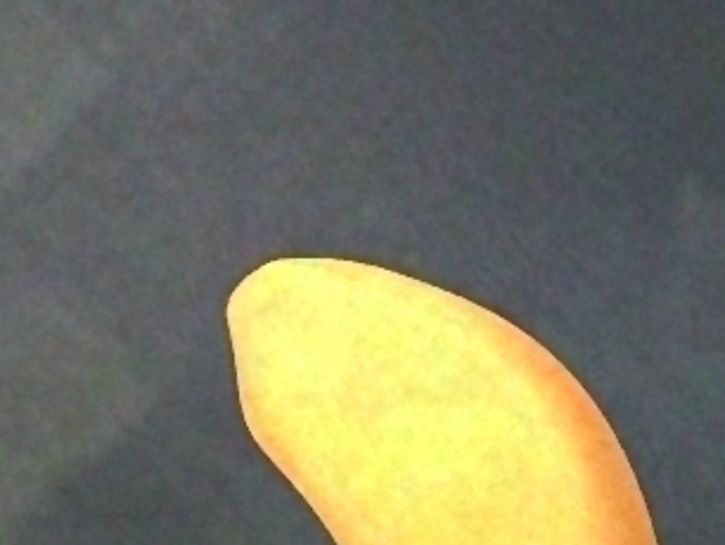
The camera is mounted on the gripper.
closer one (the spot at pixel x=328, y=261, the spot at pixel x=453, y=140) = The spot at pixel x=328, y=261.
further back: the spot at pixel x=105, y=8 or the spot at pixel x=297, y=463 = The spot at pixel x=105, y=8.
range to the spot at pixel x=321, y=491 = 107 millimetres.
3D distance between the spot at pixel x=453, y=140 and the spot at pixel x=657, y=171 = 23 millimetres.
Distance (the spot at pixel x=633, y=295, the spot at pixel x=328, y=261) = 79 millimetres.
